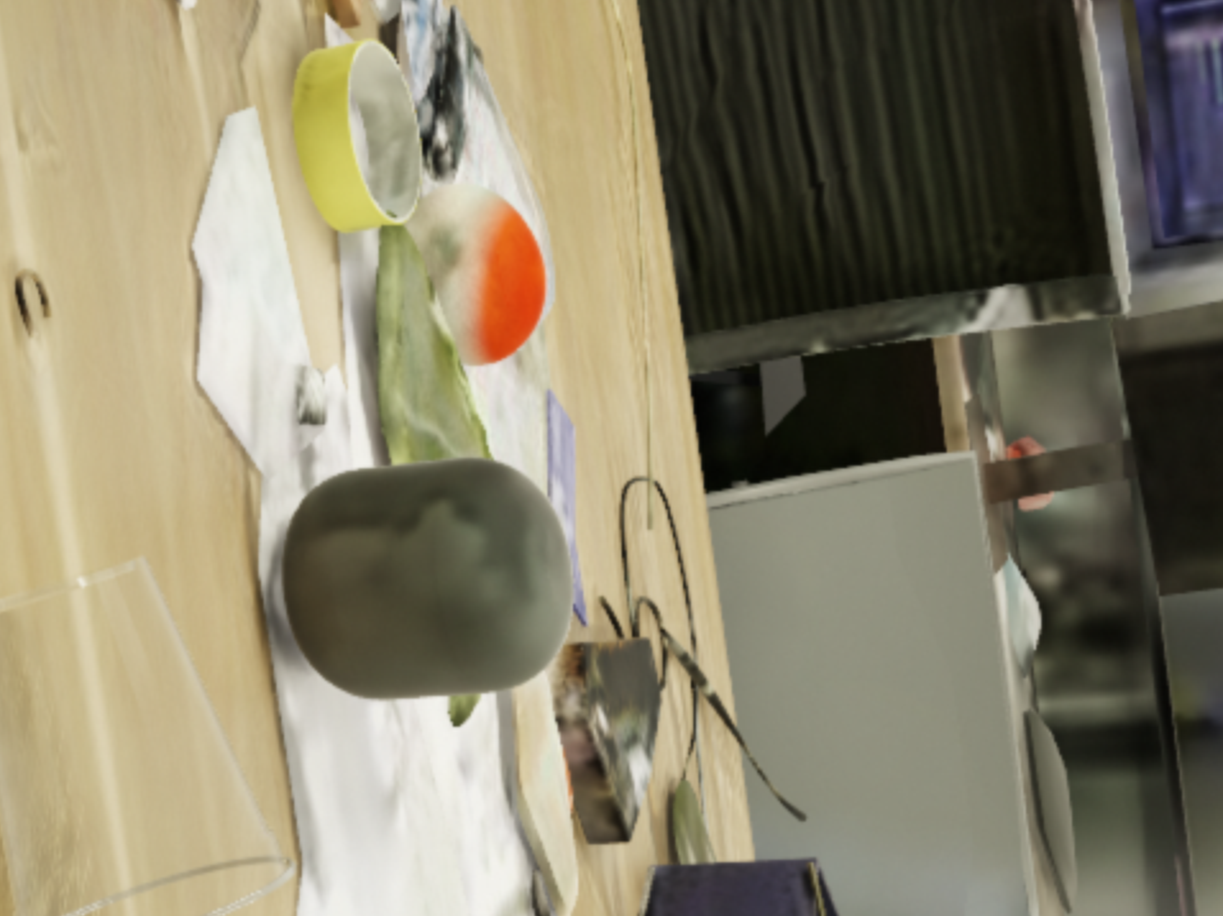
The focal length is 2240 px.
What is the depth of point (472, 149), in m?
1.169
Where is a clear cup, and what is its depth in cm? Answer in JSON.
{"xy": [159, 758], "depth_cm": 65.1}
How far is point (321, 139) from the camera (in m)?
0.968
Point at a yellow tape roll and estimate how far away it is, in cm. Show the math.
Pixel: (395, 124)
Endpoints: (339, 46), (375, 227)
Apparent span = sqrt((375 - 339)**2 + (227 - 46)**2) = 185 px
Physical span ~ 8.0 cm
Depth = focal length * physical span / apparent span = 2240 * 8.0 / 185 = 96.9 cm
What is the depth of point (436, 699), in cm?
105.5
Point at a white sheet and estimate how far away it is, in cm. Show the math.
Pixel: (228, 257)
Endpoints: (212, 167), (275, 475)
Apparent span = sqrt((275 - 212)**2 + (475 - 167)**2) = 314 px
Physical span ~ 12.6 cm
Depth = focal length * physical span / apparent span = 2240 * 12.6 / 314 = 89.9 cm
